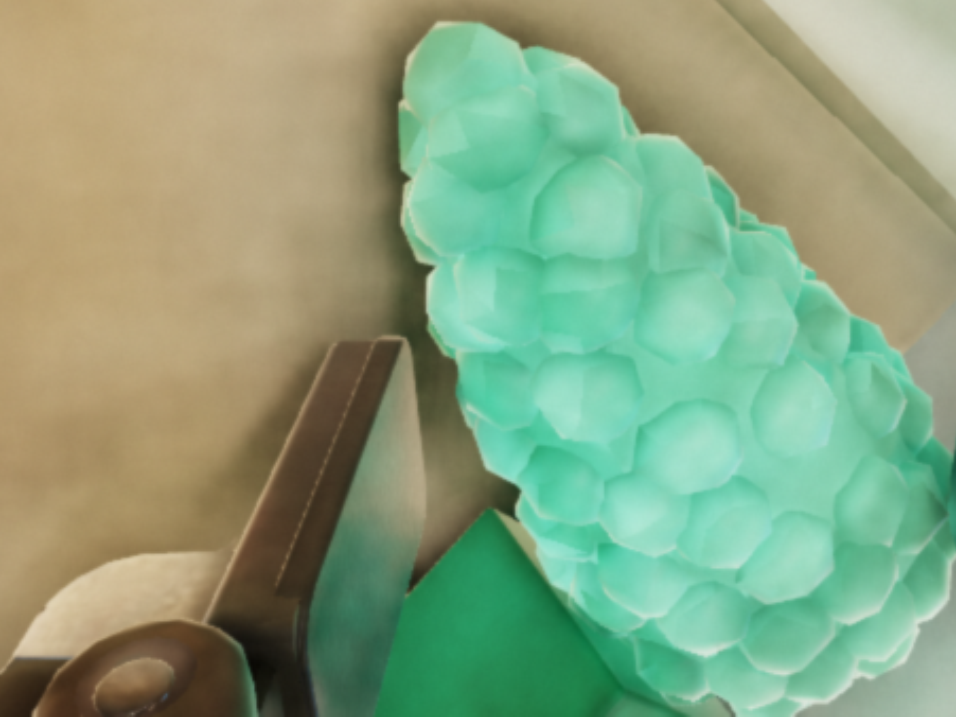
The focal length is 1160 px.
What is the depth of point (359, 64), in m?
0.10
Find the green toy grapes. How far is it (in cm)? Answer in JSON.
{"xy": [783, 450], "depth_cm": 10.0}
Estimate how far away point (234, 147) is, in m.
0.10
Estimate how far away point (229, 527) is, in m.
0.12
